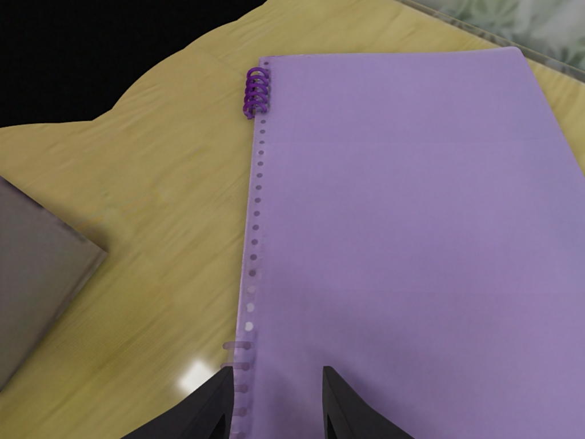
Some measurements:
Please state the horizontal and vertical adjustment that aligns the gripper's axis with the spot at <528, 266>. I need it in centimeters.
Answer:
right 13.4, up 1.5
In end-effector terms, how much left/right and up/down until the tool tip points at the spot at <489, 148> (centimeters)?
Answer:
right 13.7, up 7.8
On which side, left or right, of the fingers is the spot at <417, 266>?
Answer:
right
Does pointing the jaws straight at the spot at <417, 266> require an upward or a downward shift in the gripper camera image?
Answer:
up
If the end effector travels 6 cm straight along where it's pointed, does it stop short of the spot at <489, 148>?
Answer:
Yes
I need the approach-axis distance from the fingertips to the spot at <417, 266>. I need it in centimeters. Just the number.
Answer:
7.2
